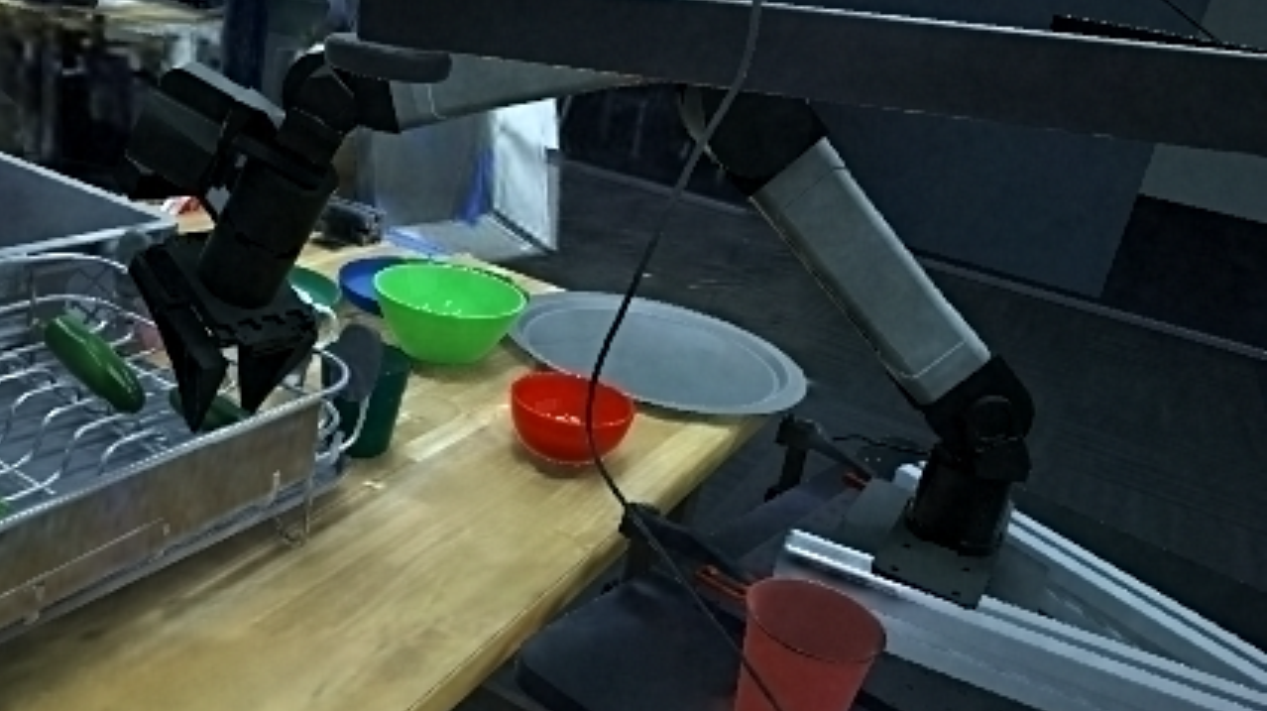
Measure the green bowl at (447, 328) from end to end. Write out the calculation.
Actual size ~ 13.2 cm
Edge pixels: (384, 315), (516, 315)
Size in pixels = 516 - 384 = 132 px
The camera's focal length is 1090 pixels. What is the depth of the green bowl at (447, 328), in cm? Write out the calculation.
Distance = focal length * actual size / size in pixels = 1090 * 13.2 / 132 = 109.0 cm
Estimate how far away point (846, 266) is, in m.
0.699
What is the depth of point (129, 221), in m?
1.053
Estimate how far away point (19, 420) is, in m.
0.814
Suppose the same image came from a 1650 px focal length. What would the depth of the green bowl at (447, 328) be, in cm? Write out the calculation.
Distance = focal length * actual size / size in pixels = 1650 * 13.2 / 132 = 165.0 cm
